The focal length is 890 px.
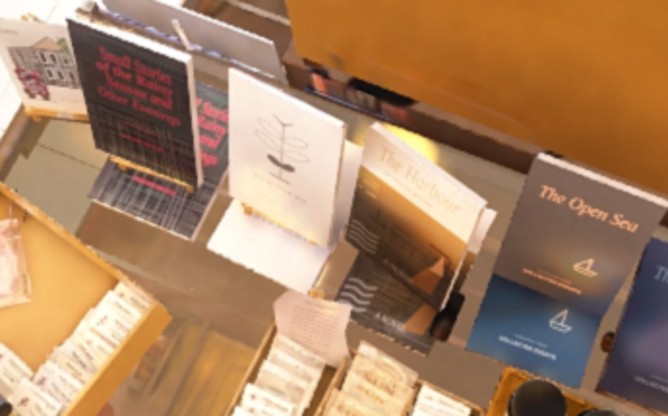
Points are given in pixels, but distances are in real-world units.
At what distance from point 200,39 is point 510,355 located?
603 millimetres

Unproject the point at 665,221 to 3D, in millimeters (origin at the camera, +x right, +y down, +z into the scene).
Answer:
(423, 17, 1116)

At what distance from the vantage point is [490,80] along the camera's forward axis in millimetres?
984

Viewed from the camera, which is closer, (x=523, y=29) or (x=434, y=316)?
(x=523, y=29)

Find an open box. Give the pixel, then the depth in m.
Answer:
(55,287), 1.130 m

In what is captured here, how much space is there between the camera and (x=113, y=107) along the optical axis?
1058 millimetres

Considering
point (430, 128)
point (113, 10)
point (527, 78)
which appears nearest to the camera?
point (527, 78)

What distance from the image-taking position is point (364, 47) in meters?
1.044

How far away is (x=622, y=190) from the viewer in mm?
883

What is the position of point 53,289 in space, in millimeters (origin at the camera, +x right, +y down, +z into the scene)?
(-354, 103, 1129)

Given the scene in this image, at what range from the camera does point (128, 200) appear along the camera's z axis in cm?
114.9

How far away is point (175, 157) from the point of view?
1080 mm

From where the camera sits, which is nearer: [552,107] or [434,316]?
[552,107]

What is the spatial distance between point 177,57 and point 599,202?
0.465 meters

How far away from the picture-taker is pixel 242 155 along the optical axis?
1035 mm

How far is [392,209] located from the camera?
3.151 feet

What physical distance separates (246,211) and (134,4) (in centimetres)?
35.4

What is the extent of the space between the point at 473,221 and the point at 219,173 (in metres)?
0.401
